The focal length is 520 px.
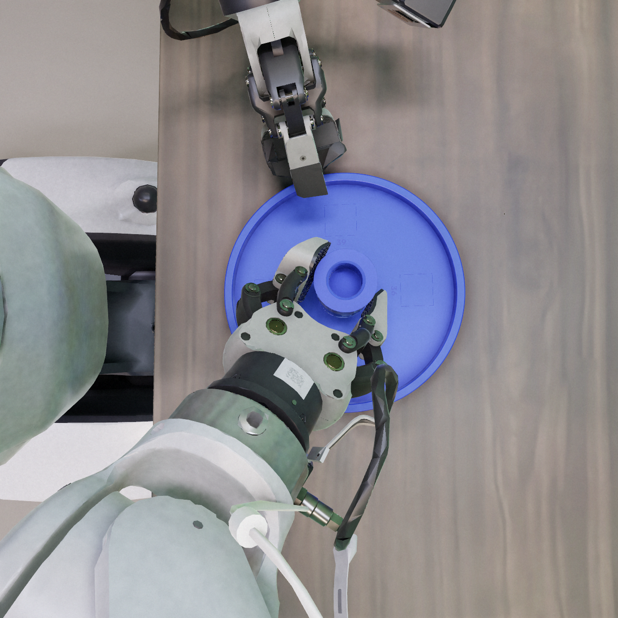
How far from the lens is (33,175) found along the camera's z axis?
2.909 ft

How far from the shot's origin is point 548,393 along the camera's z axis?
0.435 meters

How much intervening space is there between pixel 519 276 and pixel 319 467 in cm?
23.7

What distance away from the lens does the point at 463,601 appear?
17.01 inches

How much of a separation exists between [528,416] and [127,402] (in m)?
0.681

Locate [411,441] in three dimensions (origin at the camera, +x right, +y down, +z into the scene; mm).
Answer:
(87, 113, 440)

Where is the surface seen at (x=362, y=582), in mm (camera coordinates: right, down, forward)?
(45, 232, 438)

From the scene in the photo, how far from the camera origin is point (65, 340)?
347 mm

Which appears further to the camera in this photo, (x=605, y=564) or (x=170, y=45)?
(x=170, y=45)

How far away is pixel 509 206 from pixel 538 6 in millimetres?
178

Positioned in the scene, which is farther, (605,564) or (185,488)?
(605,564)

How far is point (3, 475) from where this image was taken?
86.3 cm

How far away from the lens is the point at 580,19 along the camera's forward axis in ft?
1.463

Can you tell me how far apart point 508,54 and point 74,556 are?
48.2cm

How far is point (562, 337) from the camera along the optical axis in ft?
1.430

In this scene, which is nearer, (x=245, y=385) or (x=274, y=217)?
(x=245, y=385)

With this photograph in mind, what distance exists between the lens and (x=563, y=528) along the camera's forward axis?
16.91 inches
